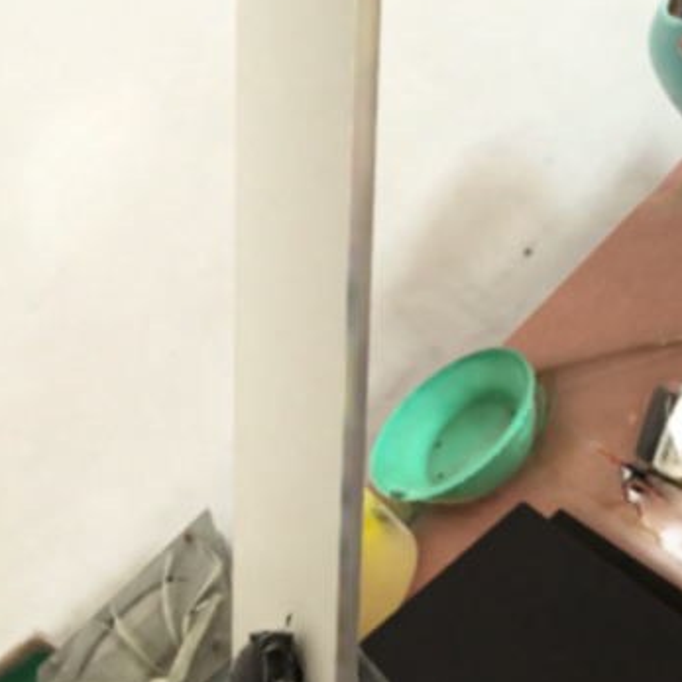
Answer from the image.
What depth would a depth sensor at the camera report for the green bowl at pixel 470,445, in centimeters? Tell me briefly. 70.4 cm, roughly.
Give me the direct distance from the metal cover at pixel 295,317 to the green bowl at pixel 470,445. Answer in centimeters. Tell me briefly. My estimate is 63.2 cm.
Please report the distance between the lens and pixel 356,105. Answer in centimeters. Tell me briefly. About 4.8 cm.
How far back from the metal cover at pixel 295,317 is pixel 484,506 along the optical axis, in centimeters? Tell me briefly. My estimate is 58.5 cm.
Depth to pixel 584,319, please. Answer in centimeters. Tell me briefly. It's 73.1 cm away.
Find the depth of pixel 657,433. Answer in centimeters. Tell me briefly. About 59.2 cm from the camera.
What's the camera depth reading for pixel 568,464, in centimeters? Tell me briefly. 63.8 cm, roughly.
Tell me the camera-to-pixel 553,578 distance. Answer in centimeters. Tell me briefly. 53.4 cm from the camera.
